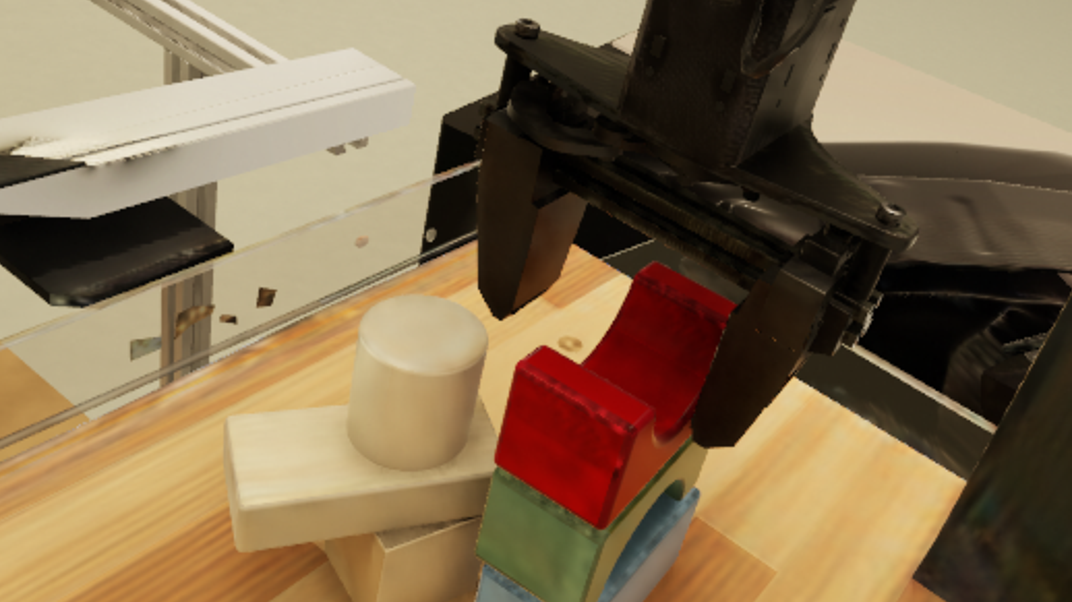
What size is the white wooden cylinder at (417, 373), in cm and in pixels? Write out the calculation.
Physical size ≈ 4.0 cm
Opposite edges: (404, 471), (429, 296)
Size in pixels = √((429 − 404)² + (471 − 296)²) = 177 px
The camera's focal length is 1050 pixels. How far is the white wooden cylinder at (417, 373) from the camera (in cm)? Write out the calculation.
Depth = focal length × physical size ÷ size in pixels = 1050 × 4.0 ÷ 177 = 23.7 cm
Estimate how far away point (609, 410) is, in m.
0.21
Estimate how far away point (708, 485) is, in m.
0.33
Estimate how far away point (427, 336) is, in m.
0.23
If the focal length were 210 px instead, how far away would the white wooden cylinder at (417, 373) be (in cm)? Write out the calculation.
Depth = focal length × physical size ÷ size in pixels = 210 × 4.0 ÷ 177 = 4.7 cm
